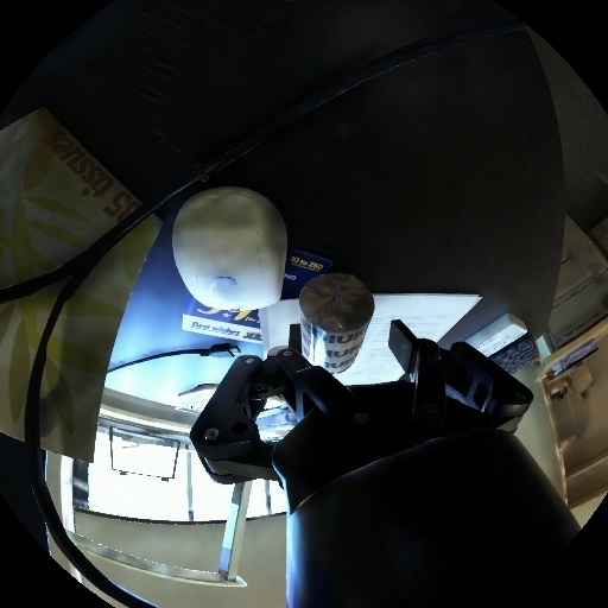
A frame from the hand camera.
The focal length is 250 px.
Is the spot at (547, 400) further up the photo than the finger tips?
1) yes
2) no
2) no
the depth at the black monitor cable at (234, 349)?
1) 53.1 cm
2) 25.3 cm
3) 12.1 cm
2) 25.3 cm
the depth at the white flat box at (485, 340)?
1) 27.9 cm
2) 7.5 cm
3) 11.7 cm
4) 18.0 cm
1) 27.9 cm
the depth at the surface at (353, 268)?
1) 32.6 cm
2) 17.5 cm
2) 17.5 cm
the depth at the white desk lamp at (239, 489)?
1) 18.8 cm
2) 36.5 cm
2) 36.5 cm
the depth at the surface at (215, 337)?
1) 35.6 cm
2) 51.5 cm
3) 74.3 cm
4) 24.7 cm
4) 24.7 cm
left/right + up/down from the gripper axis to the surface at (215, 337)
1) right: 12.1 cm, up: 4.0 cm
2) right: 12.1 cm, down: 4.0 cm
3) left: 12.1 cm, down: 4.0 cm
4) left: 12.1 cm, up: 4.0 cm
3) left: 12.1 cm, down: 4.0 cm
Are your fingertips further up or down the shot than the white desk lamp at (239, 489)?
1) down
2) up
2) up
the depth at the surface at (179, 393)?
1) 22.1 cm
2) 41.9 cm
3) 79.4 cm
2) 41.9 cm
